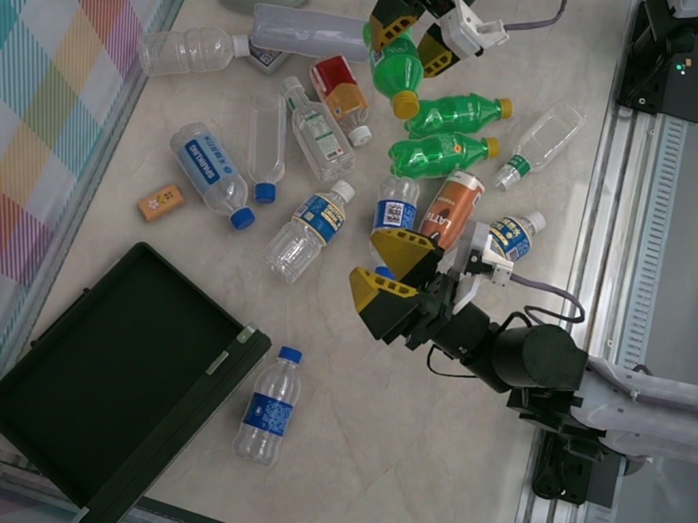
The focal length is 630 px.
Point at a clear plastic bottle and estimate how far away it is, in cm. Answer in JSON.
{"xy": [548, 139], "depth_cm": 92.0}
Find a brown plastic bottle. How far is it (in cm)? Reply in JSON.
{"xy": [465, 192], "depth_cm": 88.5}
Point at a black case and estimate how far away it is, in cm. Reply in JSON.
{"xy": [130, 385], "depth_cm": 84.7}
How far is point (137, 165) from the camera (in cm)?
93.6
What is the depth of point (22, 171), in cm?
80.3
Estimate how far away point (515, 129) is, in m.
0.984
